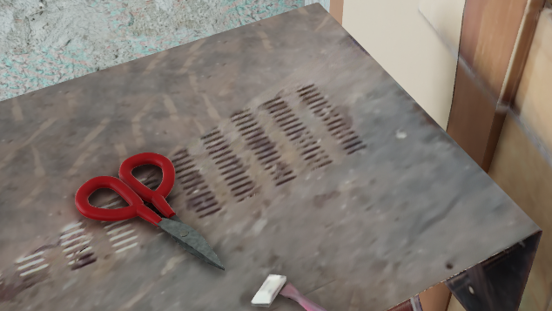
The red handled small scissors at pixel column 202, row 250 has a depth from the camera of 427 millimetres.
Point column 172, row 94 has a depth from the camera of 552 millimetres.
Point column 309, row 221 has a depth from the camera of 446 millimetres.
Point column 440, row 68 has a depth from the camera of 701 millimetres.
